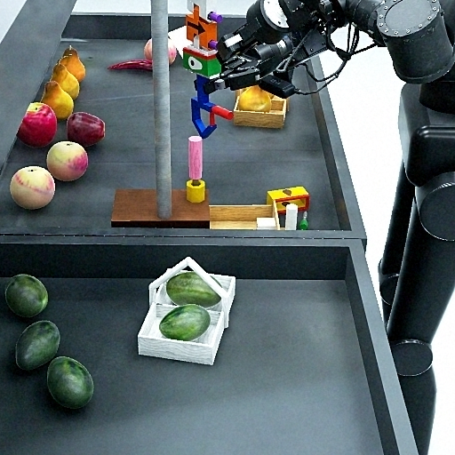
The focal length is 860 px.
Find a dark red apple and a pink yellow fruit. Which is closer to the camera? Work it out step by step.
Dark red apple: at (82, 134), depth ≈ 184.3 cm
Pink yellow fruit: at (27, 189), depth ≈ 161.7 cm
Depths: 161.7 < 184.3
Answer: pink yellow fruit
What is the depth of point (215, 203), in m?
1.697
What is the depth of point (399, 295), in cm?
168.8
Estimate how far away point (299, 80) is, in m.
2.230
